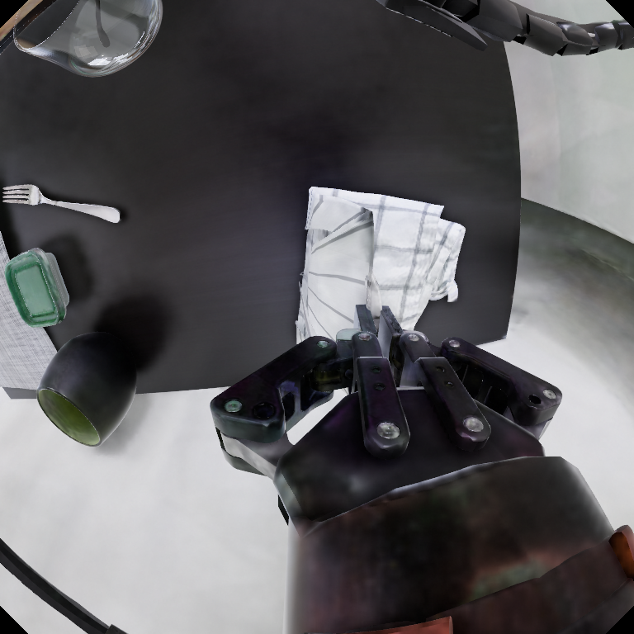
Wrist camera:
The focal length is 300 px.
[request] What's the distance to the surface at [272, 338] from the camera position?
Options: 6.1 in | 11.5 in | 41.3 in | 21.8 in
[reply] 11.5 in
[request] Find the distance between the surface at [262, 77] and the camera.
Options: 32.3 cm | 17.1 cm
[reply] 17.1 cm
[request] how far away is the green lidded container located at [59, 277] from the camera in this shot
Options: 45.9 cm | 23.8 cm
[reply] 23.8 cm
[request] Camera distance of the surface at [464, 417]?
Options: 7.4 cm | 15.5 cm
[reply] 7.4 cm
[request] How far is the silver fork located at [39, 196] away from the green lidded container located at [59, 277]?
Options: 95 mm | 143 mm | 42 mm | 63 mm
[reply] 95 mm
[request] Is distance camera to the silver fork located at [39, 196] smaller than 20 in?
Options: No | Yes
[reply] Yes
